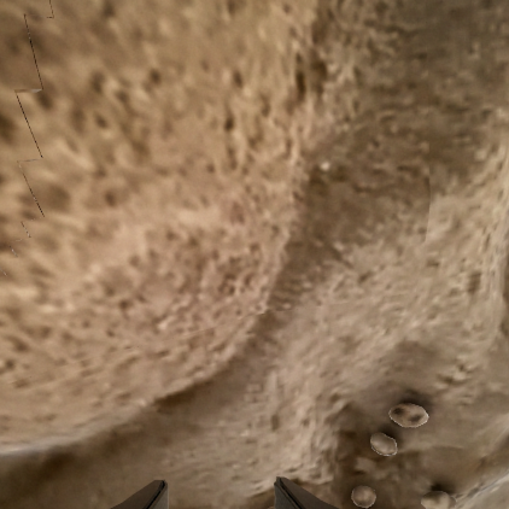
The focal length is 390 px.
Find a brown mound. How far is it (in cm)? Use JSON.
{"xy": [187, 167], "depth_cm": 16.4}
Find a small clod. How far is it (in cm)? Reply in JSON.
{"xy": [415, 419], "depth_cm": 27.8}
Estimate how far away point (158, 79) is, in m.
0.146
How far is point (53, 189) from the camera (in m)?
0.138
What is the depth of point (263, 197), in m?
0.195
